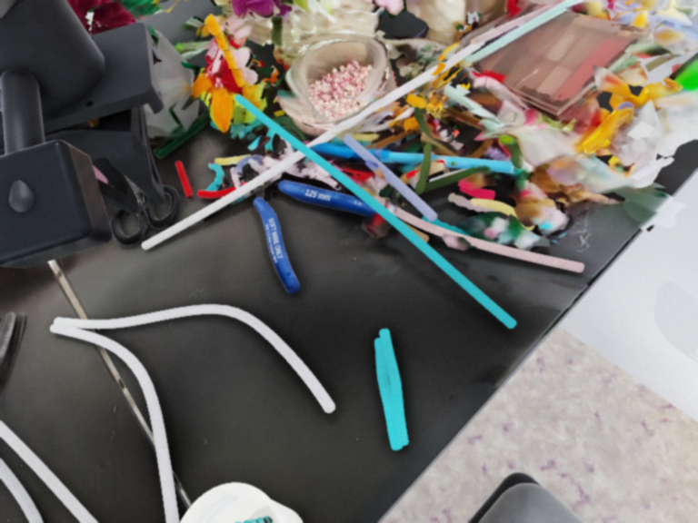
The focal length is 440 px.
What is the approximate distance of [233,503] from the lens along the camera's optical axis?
22.9 centimetres

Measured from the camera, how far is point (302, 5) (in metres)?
0.340

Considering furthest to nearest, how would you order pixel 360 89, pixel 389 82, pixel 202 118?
pixel 202 118 > pixel 360 89 > pixel 389 82

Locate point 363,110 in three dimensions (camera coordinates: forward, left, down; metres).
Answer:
(0.344, -0.012, -0.118)

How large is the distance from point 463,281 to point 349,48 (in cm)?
24.7

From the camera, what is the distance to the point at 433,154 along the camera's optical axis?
32.4 cm

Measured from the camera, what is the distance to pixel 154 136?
41.2 centimetres

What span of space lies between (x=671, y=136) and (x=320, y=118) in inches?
10.29

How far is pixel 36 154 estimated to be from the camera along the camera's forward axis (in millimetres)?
174

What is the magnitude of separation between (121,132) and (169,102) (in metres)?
0.183

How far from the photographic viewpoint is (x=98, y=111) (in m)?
0.215

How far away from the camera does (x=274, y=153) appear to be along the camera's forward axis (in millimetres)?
369

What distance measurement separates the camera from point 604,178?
272mm

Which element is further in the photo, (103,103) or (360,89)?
(360,89)

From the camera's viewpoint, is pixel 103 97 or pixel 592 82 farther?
pixel 592 82

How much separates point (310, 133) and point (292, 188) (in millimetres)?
50

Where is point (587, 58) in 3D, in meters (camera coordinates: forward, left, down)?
(0.273, -0.147, -0.125)
